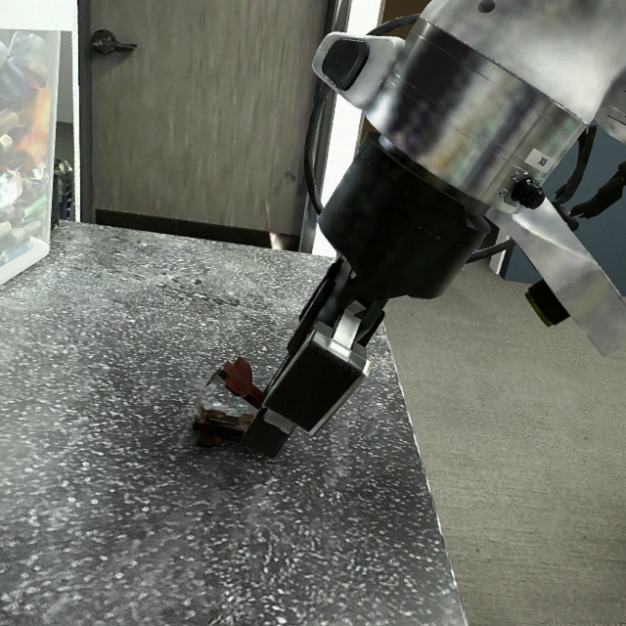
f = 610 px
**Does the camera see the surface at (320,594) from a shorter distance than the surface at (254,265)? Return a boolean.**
True

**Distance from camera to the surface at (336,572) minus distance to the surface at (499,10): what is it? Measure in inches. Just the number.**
2.4

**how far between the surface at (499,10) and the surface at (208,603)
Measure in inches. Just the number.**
10.6

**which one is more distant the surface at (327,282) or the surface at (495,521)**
surface at (495,521)

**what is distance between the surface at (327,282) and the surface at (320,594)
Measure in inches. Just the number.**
5.8

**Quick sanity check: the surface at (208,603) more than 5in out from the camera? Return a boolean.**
True

